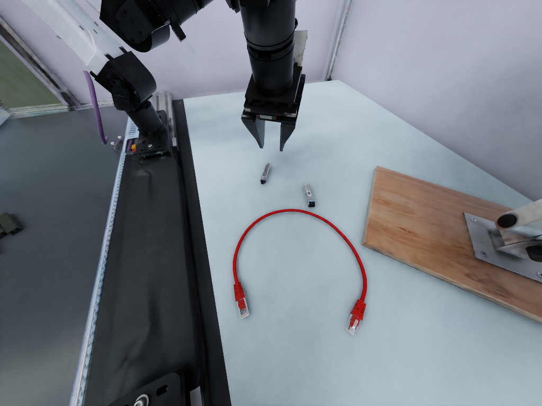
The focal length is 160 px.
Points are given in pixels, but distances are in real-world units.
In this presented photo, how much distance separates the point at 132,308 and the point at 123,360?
0.180 ft

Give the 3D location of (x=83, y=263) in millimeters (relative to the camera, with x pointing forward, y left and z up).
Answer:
(257, 306, -99)

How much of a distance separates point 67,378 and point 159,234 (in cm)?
18.4

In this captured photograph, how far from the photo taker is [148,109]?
376mm

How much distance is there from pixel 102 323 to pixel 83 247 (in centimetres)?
14.5

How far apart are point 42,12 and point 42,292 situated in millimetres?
433

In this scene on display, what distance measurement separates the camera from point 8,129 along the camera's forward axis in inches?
18.00

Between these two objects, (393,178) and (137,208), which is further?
(393,178)

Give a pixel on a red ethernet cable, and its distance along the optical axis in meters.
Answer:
[235,256], 0.263 meters

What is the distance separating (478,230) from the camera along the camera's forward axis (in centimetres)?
29.2

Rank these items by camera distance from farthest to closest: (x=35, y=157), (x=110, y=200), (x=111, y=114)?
(x=111, y=114) > (x=35, y=157) > (x=110, y=200)

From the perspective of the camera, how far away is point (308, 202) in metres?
0.327

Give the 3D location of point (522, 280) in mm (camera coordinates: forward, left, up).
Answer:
(247, -394, -122)

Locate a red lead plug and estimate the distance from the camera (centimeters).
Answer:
(357,313), 22.0 centimeters

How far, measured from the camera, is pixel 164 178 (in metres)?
0.362

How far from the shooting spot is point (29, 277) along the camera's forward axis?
24.4cm

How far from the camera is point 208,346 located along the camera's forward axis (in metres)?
0.216

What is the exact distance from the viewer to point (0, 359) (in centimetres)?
19.2

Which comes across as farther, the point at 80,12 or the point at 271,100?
the point at 80,12
